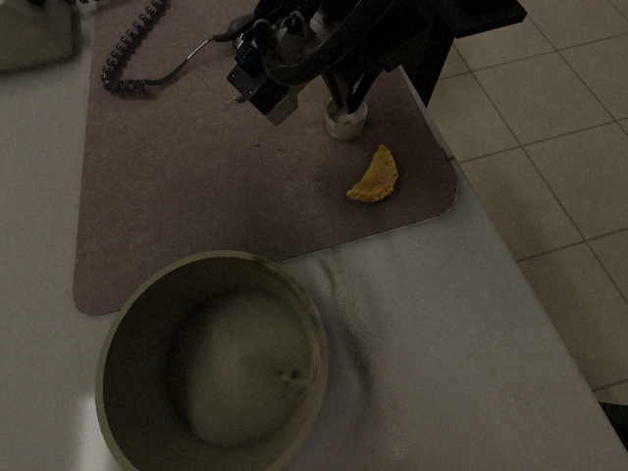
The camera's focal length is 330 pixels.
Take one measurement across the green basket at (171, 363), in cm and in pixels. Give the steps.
Physical size ≈ 15.2 cm
Edges: (98, 360), (328, 360)
Apparent size = 328 - 98 = 230 px
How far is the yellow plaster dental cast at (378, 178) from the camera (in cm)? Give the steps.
Physical size ≈ 5.3 cm
Edges: (363, 201), (393, 158)
Apparent size = √((393 - 363)² + (201 - 158)²) = 52 px
Distance from the camera = focal length · physical size / apparent size = 330 · 5.3 / 52 = 33.6 cm
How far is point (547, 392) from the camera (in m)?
0.265
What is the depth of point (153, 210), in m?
0.335
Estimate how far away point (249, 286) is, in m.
0.291
